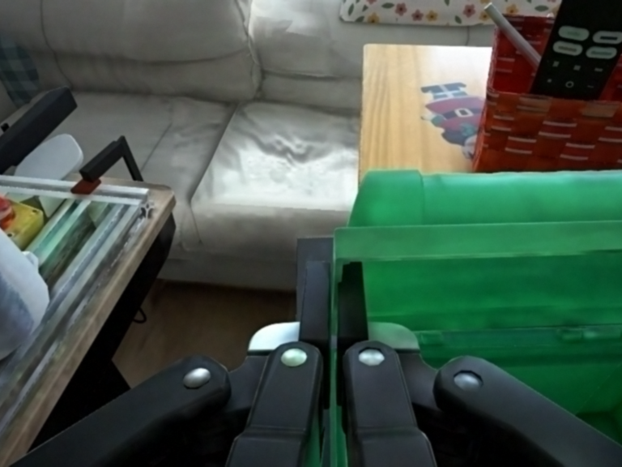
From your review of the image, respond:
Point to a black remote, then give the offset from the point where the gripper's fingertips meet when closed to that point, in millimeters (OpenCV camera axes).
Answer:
(592,47), offset (140, -115, 93)

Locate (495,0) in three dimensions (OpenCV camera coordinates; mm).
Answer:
(547, -689, 1326)

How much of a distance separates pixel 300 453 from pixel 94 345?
60.4 cm

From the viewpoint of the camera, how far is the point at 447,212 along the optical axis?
0.120m

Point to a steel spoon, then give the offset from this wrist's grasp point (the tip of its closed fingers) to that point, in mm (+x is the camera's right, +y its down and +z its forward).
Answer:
[492,14], offset (124, -176, 185)

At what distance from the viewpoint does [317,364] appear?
93mm

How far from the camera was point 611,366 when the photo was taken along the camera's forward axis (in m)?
0.178

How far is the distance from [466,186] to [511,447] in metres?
0.071

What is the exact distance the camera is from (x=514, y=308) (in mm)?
178

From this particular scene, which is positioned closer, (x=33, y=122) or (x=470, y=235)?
(x=470, y=235)

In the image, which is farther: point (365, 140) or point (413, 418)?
point (365, 140)

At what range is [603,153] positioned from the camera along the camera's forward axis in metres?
0.280

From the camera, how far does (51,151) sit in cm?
82.0

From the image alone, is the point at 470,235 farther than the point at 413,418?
Yes

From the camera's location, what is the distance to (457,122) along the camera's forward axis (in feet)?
1.318

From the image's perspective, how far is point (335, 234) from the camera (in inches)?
4.48

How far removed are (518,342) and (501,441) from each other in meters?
0.111

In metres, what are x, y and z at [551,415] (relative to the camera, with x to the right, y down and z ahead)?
(0.043, 0.032, 0.079)

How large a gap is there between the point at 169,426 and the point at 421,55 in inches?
19.64
